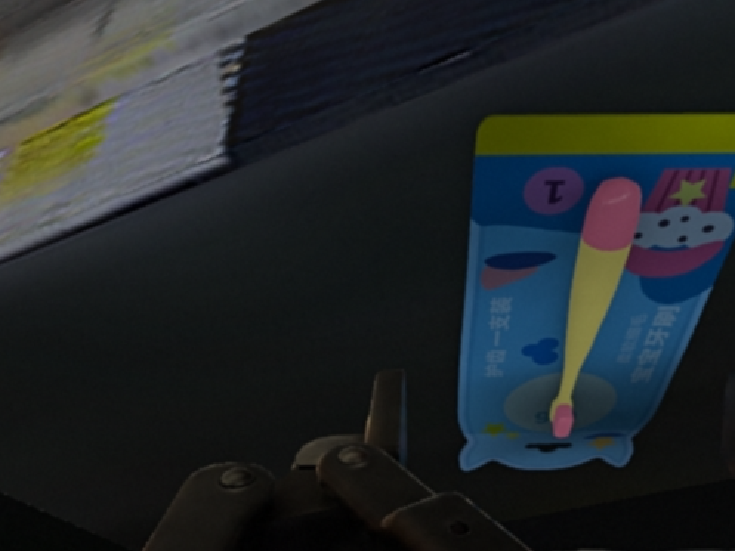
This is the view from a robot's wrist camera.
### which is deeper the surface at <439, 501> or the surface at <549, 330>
The surface at <549, 330>

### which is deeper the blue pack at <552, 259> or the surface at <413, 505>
The blue pack at <552, 259>

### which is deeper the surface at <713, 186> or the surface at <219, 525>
The surface at <713, 186>

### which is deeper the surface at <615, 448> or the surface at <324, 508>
The surface at <615, 448>

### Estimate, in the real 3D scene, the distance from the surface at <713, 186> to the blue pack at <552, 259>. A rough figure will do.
2 inches

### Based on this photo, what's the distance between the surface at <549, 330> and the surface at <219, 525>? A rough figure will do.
7 inches

